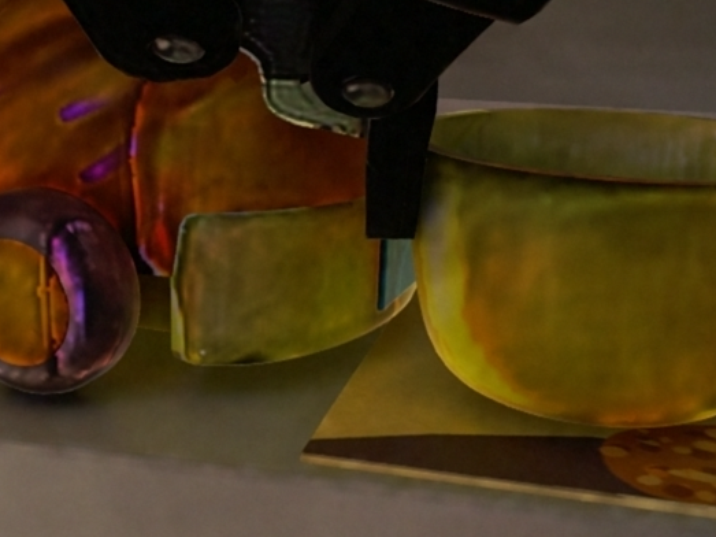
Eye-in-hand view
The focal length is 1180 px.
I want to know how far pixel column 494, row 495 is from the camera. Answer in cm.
It's about 14.3 cm away.
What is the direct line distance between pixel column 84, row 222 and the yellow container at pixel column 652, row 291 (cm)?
7.4 cm
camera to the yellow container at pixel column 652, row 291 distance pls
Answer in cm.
14.0 cm, roughly.
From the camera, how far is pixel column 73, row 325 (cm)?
Roughly 15.8 cm from the viewpoint.
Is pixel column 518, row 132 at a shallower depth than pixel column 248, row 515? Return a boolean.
False
